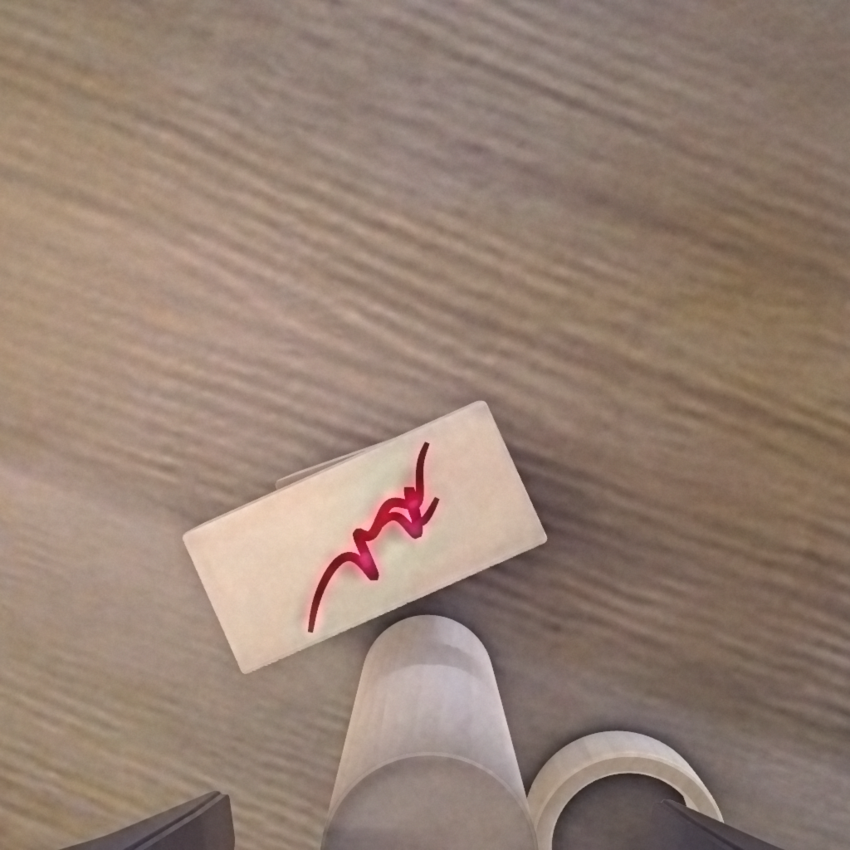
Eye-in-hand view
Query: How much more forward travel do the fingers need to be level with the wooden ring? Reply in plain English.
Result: 49mm ahead.
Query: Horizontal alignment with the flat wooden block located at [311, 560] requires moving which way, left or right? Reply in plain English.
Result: Left, that's it.
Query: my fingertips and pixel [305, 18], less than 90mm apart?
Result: no
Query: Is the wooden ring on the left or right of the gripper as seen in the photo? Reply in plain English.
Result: Right, I think.
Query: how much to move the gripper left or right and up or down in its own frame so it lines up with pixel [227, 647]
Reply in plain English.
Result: Shift 49mm left and 30mm down.
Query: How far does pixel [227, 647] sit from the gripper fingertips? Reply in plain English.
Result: I'd put it at 90mm.
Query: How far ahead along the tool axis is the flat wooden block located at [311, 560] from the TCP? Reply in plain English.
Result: 42mm along the approach axis.
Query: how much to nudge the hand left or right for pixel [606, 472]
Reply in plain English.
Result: About 37mm right, I think.
